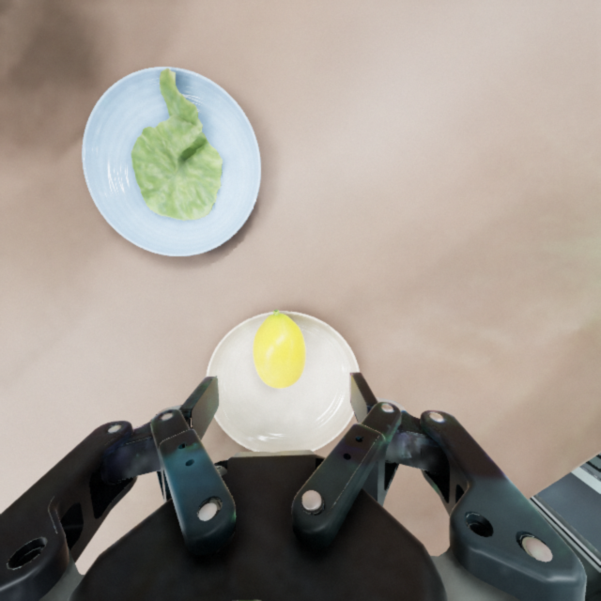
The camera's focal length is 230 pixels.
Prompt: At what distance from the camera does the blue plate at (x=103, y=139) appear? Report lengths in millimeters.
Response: 263

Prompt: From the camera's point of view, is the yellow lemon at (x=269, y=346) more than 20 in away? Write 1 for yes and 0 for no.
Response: 0

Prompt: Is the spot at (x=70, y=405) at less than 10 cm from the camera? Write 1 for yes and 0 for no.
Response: 0

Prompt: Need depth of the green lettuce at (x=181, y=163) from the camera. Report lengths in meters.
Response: 0.277

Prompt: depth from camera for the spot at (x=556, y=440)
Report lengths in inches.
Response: 13.6

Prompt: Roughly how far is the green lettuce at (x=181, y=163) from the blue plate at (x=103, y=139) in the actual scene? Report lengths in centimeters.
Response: 8.6

